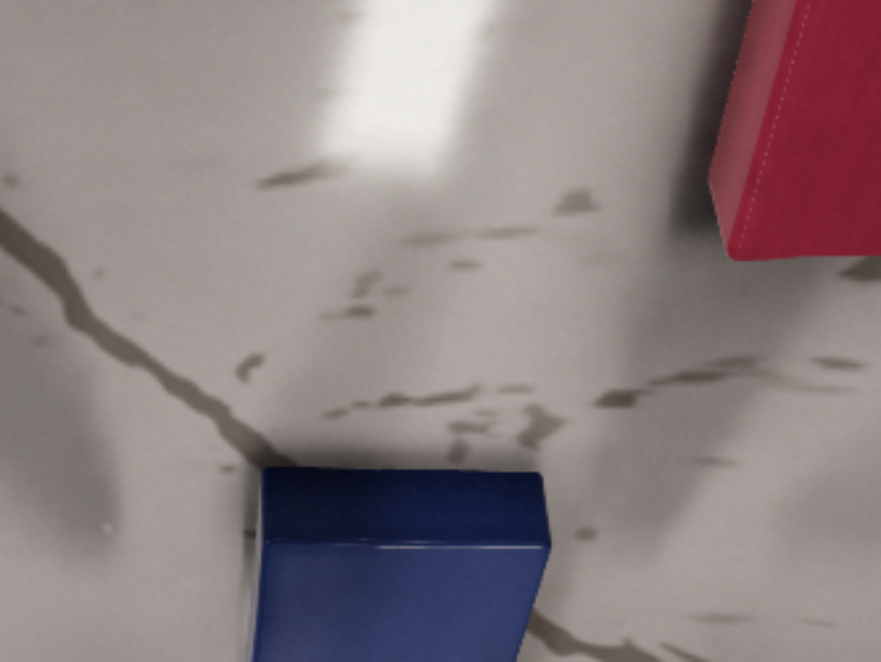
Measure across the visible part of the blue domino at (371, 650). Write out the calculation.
Real size ≈ 2.0 cm
Opposite edges: (245, 644), (516, 657)
Size in the image = sqrt((516 - 245)^2 + (657 - 644)^2) = 271 px
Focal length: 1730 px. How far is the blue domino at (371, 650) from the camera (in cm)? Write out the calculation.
Distance = focal length * real size / size in the image = 1730 * 2.0 / 271 = 12.8 cm
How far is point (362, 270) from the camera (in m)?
0.105
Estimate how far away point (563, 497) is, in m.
0.122
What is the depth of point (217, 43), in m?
0.092
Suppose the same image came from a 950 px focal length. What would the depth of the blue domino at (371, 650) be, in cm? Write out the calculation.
Distance = focal length * real size / size in the image = 950 * 2.0 / 271 = 7.0 cm
